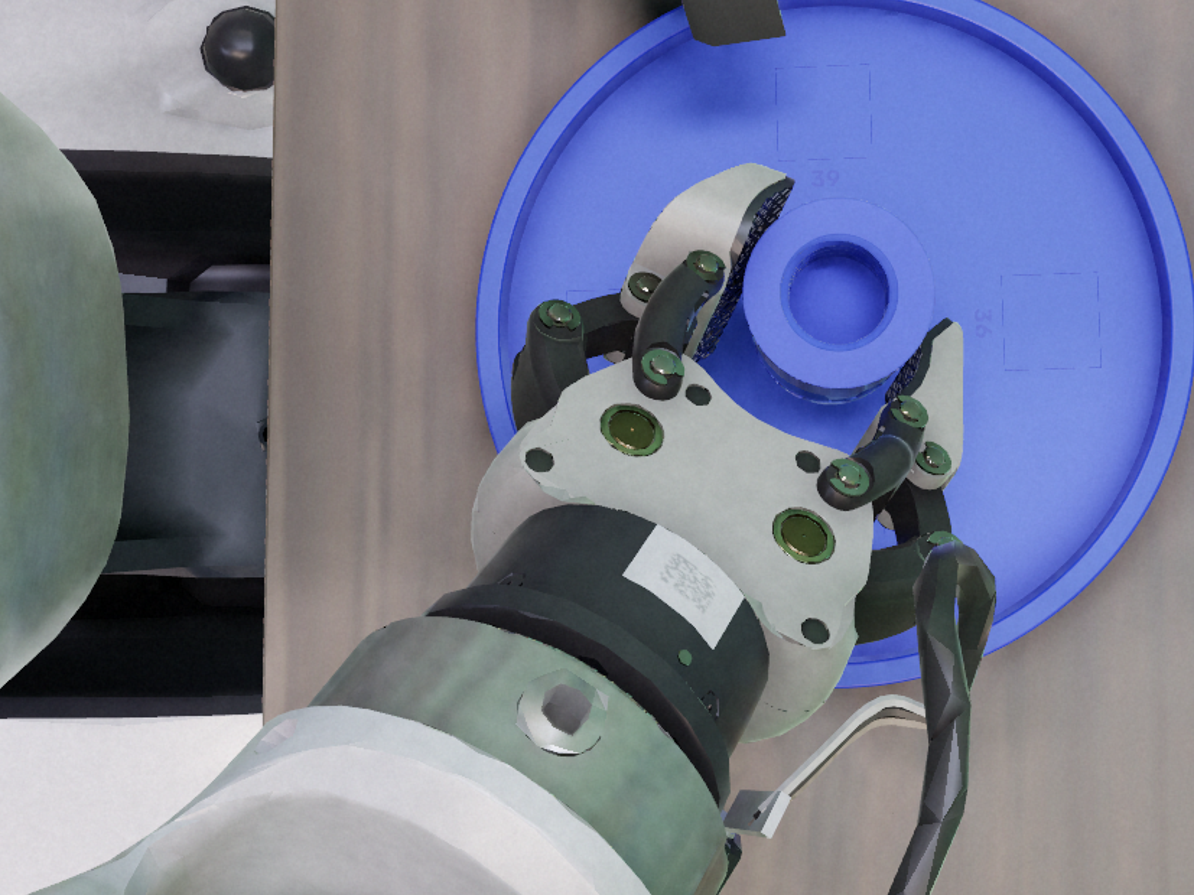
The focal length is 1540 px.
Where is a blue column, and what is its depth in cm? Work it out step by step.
Location: (835, 283)
Edge pixels: (768, 364), (907, 225)
Span in the image = sqrt((907 - 768)**2 + (364 - 225)**2) = 197 px
Actual span ~ 4.4 cm
Depth = focal length * actual span / span in the image = 1540 * 4.4 / 197 = 34.4 cm
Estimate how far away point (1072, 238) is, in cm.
43.9
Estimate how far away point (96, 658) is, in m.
0.892
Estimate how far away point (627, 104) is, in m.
0.449
